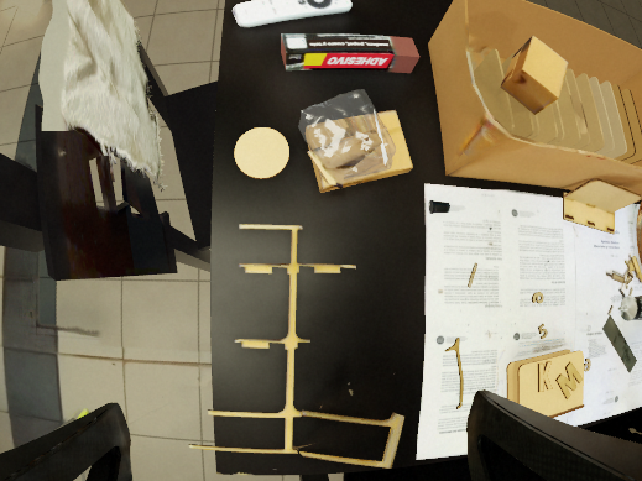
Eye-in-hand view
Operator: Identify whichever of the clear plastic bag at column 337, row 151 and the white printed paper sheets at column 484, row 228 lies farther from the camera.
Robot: The white printed paper sheets
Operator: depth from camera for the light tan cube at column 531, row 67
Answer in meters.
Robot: Approx. 0.310 meters
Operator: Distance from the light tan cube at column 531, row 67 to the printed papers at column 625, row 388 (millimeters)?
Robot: Approx. 438 millimeters
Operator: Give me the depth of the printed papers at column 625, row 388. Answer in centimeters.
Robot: Approx. 39.8 centimeters
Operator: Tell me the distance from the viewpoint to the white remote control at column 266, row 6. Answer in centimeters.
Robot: Approx. 39.8 centimeters
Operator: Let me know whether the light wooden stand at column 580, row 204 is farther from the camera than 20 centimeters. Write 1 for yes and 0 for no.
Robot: 1
